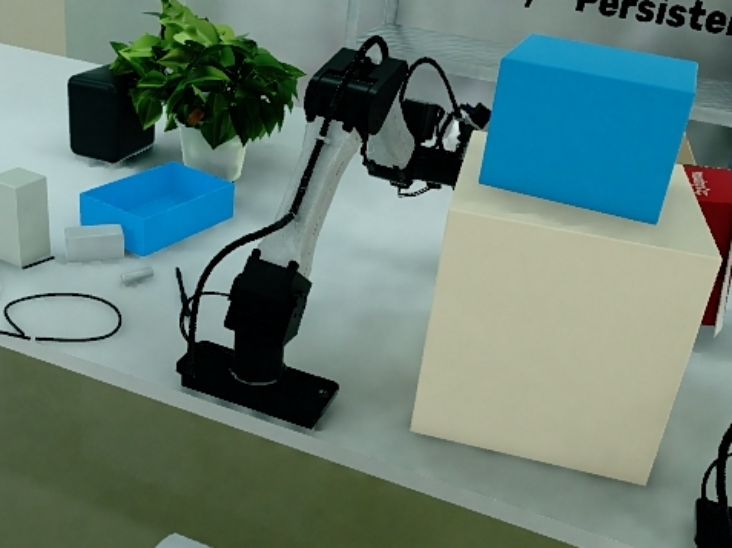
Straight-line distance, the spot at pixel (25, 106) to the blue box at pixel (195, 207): 0.79 m.
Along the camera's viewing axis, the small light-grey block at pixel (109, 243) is 1.30 m out.
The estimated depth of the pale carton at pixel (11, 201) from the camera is 1.21 m.
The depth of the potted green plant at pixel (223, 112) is 1.55 m.
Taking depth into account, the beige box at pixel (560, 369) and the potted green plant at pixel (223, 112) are 0.88 m apart.
